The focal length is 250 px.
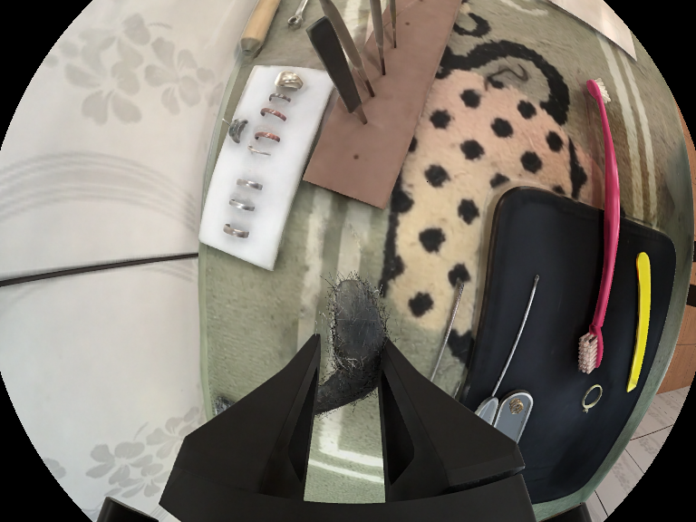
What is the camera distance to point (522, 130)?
132mm

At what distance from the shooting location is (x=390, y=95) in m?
0.14

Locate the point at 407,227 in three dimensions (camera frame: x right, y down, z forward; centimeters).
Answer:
(3.9, -2.2, 16.1)

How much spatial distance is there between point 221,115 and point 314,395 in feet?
0.77

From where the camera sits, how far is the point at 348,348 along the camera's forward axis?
92 mm

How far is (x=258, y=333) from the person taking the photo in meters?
0.20

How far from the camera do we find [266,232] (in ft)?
0.58

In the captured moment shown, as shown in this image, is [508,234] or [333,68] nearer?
[333,68]

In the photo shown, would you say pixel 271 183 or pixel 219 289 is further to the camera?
pixel 219 289

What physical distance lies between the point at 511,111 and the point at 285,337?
246 mm

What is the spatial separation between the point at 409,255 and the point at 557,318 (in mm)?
118

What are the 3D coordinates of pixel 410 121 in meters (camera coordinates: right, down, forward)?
(0.039, -0.088, 0.140)

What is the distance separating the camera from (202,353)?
8.10 inches

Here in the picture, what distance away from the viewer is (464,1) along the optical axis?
12.5 cm

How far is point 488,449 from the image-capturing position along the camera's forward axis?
0.117 feet

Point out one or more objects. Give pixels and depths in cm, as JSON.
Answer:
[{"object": "wooden dowel", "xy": [257, 18], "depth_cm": 15.0}, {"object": "pink brush", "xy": [610, 223], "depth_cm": 10.3}]

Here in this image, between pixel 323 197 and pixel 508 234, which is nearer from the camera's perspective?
pixel 508 234

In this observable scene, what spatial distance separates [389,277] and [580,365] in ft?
0.53
